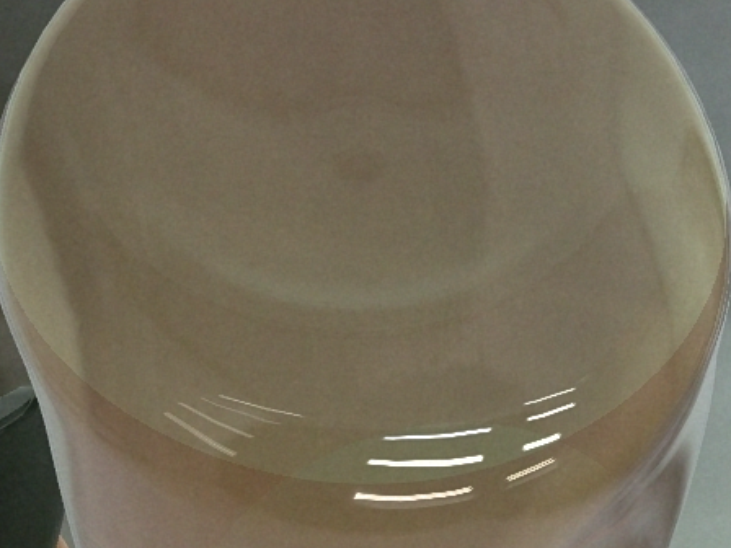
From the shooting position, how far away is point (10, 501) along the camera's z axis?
0.448 feet

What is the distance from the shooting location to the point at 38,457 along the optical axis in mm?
145

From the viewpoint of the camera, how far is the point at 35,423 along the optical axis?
0.143 metres

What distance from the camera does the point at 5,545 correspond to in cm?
13.6

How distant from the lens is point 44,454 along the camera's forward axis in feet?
0.482
